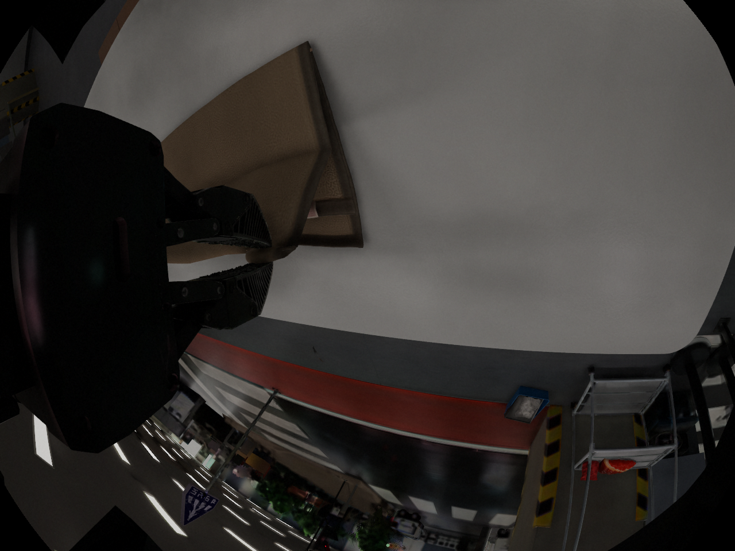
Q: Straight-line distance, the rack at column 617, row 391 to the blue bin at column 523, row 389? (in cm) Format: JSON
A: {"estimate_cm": 59.0}
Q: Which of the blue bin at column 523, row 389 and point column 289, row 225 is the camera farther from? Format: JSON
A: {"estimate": "blue bin at column 523, row 389"}
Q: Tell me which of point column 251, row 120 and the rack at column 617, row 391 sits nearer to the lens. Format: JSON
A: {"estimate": "point column 251, row 120"}
